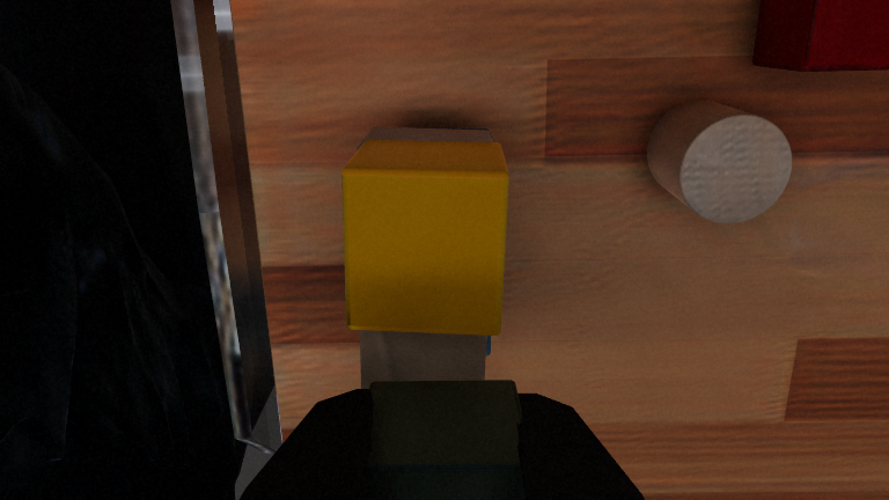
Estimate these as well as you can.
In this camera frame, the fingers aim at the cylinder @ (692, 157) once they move up.
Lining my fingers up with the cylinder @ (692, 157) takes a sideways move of 6.3 cm to the right.
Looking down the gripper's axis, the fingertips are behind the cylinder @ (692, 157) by 5.4 cm.
